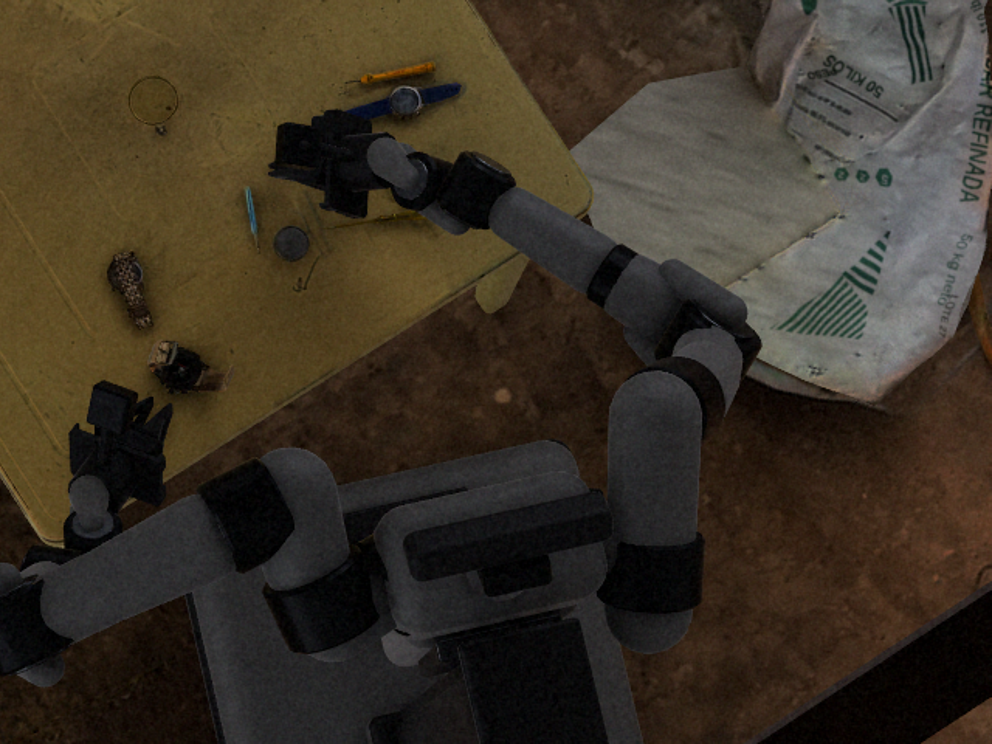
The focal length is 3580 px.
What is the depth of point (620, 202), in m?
4.367
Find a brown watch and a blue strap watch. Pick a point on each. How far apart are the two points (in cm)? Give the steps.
Brown watch: pixel (120, 270), depth ≈ 367.6 cm
Blue strap watch: pixel (408, 98), depth ≈ 372.7 cm
Gap in the image plane ≈ 34.7 cm
Depth gap = 372.7 − 367.6 = 5.1 cm
Straight-line distance = √(gap in the image plane² + depth gap²) = √(34.7² + 5.1²) = 35.1 cm
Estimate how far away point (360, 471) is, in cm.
436.8
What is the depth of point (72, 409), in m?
3.666
